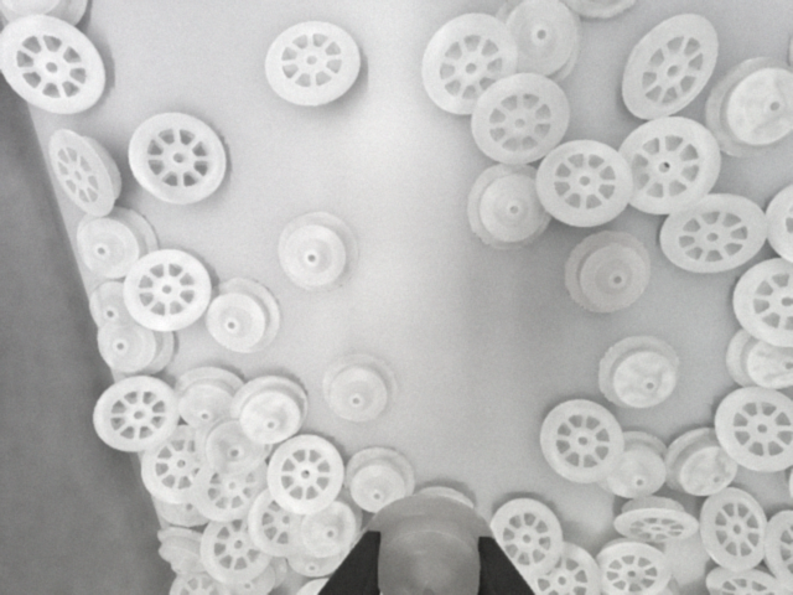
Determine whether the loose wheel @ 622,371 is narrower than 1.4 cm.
No.

